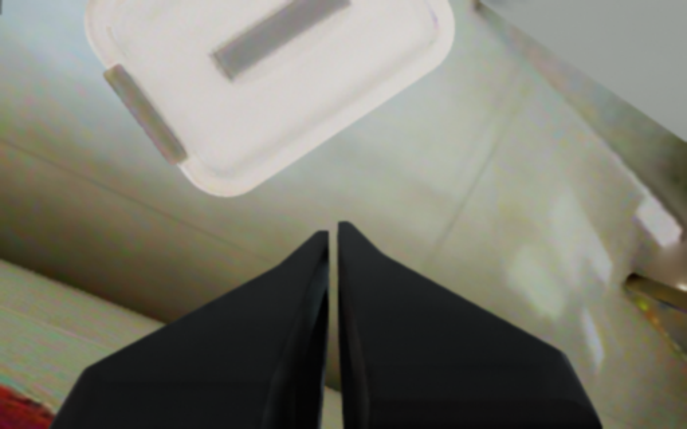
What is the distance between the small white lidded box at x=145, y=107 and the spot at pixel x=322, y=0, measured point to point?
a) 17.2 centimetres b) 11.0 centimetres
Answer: a
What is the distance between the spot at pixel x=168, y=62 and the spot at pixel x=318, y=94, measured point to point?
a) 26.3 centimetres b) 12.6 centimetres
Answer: b
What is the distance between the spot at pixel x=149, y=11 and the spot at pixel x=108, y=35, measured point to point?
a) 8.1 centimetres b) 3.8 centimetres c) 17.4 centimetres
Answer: b
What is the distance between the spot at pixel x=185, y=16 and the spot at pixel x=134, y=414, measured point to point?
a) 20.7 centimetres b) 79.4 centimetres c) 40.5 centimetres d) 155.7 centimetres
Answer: c
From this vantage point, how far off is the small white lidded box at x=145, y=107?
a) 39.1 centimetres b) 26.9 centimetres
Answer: a
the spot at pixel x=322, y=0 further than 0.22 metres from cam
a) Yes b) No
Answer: a
